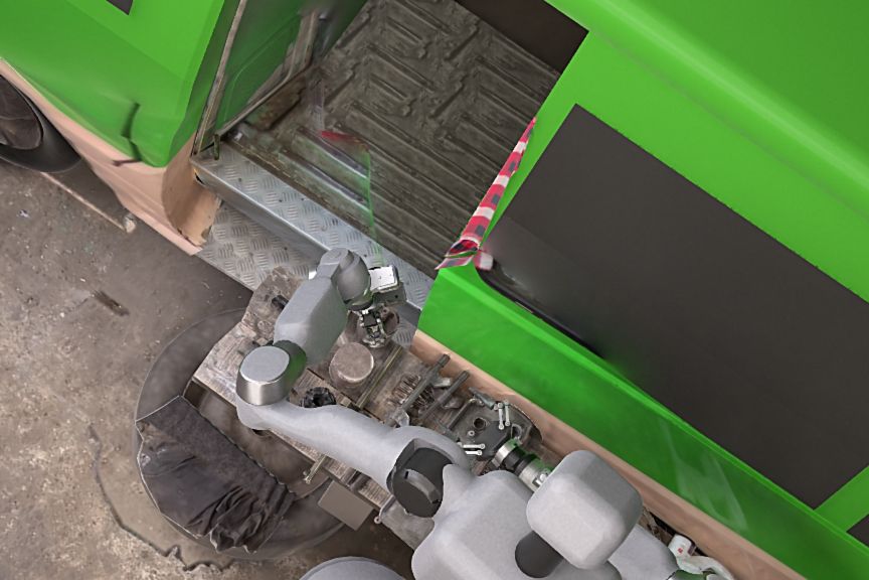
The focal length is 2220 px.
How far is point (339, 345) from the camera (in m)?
4.387
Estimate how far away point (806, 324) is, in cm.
369.1
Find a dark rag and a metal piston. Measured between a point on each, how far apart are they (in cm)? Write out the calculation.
Dark rag: at (204, 467), depth ~ 460.3 cm
Metal piston: at (347, 371), depth ~ 430.8 cm
Gap in the image plane ~ 38.1 cm
Depth gap = 460.3 - 430.8 = 29.5 cm
Straight-line distance = sqrt(gap in the image plane**2 + depth gap**2) = sqrt(38.1**2 + 29.5**2) = 48.2 cm
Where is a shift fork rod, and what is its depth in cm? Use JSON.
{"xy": [400, 417], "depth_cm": 431.3}
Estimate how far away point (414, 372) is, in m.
4.408
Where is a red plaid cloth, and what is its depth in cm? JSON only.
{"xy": [477, 221], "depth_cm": 388.3}
